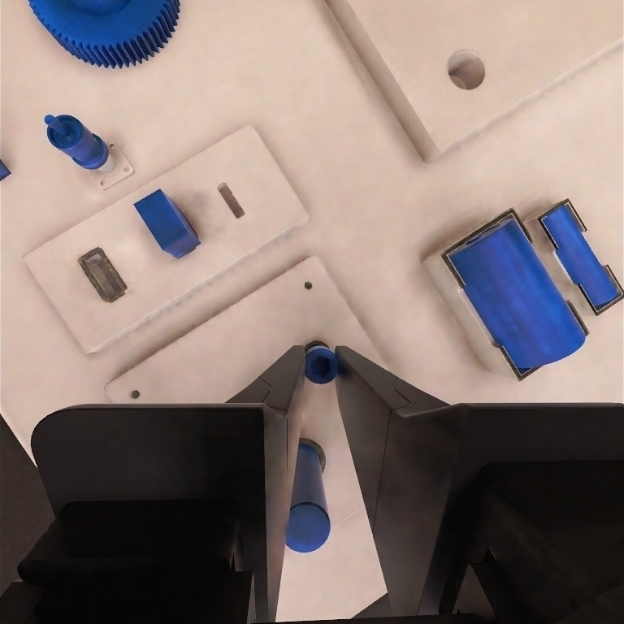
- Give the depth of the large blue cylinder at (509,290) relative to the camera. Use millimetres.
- 117 millimeters.
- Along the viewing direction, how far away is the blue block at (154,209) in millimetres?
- It's about 114 millimeters away.
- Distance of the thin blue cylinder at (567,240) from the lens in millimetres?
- I'd say 136 millimeters.
